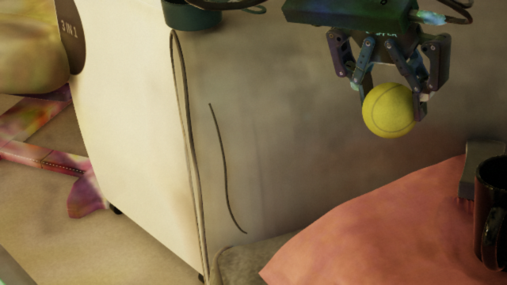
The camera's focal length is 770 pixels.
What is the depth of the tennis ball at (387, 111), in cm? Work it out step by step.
Actual size ≈ 6.4 cm
Endpoints: (383, 83), (392, 138)
Apparent size = √((392 - 383)² + (138 - 83)²) = 56 px
Distance from the camera = focal length · actual size / apparent size = 770 · 6.4 / 56 = 88.0 cm
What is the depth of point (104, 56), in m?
1.512
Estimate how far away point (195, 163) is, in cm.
107.1
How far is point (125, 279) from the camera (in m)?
1.672
